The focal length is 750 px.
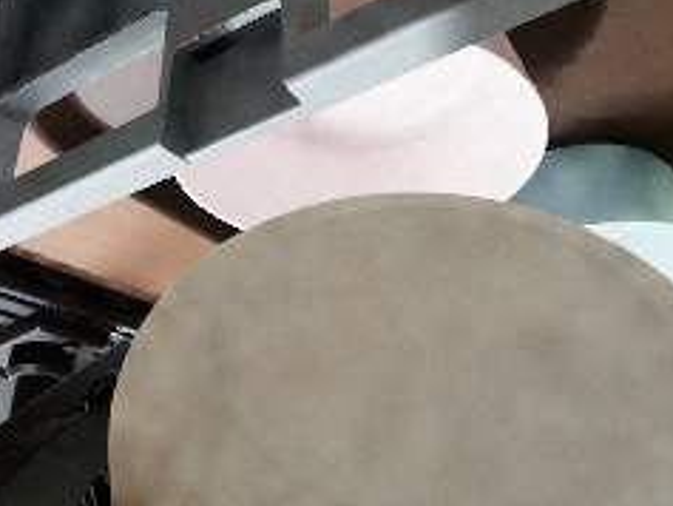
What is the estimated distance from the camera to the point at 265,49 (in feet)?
0.485

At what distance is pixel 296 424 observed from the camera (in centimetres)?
5.8

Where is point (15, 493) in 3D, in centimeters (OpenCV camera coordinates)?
(-2.7, 2.0, 6.6)

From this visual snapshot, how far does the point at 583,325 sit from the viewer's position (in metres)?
0.067

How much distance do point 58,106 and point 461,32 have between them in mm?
200

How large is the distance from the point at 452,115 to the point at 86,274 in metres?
0.240

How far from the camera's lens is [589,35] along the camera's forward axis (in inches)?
10.11

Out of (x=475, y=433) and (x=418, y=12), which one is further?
(x=418, y=12)

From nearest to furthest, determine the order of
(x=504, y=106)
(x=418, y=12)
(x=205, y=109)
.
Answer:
(x=418, y=12), (x=205, y=109), (x=504, y=106)

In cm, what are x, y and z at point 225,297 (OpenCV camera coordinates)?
(-1.0, 0.4, 7.0)

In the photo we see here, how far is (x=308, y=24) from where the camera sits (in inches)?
5.43

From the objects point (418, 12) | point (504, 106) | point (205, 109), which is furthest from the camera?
point (504, 106)

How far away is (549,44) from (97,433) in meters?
0.226

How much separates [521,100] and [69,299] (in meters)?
0.282

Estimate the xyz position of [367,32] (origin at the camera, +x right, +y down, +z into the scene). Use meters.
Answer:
(0.005, -0.037, 0.124)

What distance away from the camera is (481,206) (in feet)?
0.274

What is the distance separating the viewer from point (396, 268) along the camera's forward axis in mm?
74

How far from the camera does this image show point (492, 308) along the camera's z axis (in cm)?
6.9

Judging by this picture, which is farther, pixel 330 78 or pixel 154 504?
pixel 330 78

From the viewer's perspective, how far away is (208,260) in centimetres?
7.6

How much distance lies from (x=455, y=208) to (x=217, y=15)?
0.295ft

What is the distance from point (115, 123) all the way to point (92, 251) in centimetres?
12.3

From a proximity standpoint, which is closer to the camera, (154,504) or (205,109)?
(154,504)
